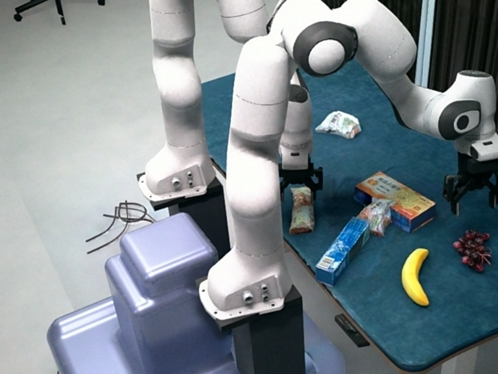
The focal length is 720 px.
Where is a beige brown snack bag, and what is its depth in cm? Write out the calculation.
Position in the image: (306, 224)
Opposite edges: (292, 210), (313, 210)
Span in the image = 313 - 292 = 21 px
Actual span ≈ 5.5 cm
Depth = focal length · actual span / span in the image = 720 · 5.5 / 21 = 188.6 cm
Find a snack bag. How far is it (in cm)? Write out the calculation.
Position in the image: (378, 210)
Opposite edges: (363, 208), (390, 220)
Span in the image = √((390 - 363)² + (220 - 208)²) = 30 px
Actual span ≈ 7.7 cm
Depth = focal length · actual span / span in the image = 720 · 7.7 / 30 = 184.8 cm
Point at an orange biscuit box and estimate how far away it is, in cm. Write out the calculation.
Position in the image: (408, 216)
Opposite edges: (361, 183), (428, 221)
Span in the image = √((428 - 361)² + (221 - 183)²) = 77 px
Actual span ≈ 20.8 cm
Depth = focal length · actual span / span in the image = 720 · 20.8 / 77 = 194.5 cm
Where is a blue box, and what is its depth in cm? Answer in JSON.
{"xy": [332, 263], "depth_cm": 170.3}
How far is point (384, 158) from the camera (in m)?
2.116
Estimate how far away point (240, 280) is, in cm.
161.9
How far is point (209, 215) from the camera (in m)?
2.113
